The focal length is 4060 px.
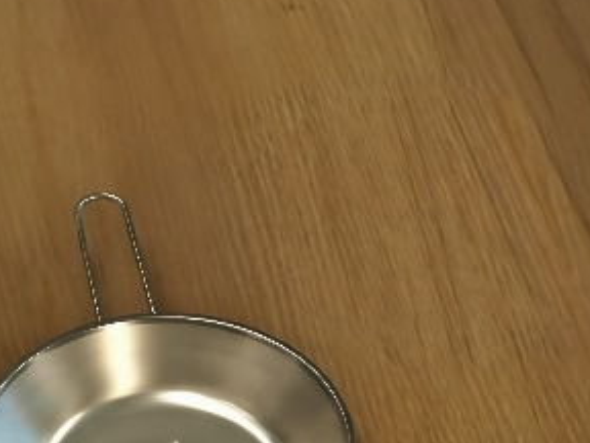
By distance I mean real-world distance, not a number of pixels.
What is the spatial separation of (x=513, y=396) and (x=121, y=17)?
0.263m

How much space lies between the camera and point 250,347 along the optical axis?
148.6 centimetres

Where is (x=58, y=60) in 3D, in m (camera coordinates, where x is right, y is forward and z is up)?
(-0.095, 1.633, 0.065)

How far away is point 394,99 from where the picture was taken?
63.70 inches

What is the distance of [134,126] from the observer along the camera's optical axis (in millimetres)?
1604

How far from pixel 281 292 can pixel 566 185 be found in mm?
127

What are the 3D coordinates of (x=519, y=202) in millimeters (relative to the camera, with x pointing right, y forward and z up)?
(87, 1574, 8)

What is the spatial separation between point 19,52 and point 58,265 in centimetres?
12.7

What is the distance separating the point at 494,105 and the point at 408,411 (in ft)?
0.575

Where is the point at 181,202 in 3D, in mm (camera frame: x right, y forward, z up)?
(-44, 1572, 8)

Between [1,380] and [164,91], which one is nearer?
[1,380]

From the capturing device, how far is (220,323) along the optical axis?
1.489 metres

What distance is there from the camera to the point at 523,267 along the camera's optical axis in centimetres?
154.7

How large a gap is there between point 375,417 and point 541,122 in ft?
0.585

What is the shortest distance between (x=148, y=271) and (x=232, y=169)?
0.218 feet

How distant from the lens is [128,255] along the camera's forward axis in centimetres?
155.0

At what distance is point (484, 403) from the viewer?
1.494 metres

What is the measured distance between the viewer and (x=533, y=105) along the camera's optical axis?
161.6cm

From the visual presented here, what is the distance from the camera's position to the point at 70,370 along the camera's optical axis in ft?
4.864
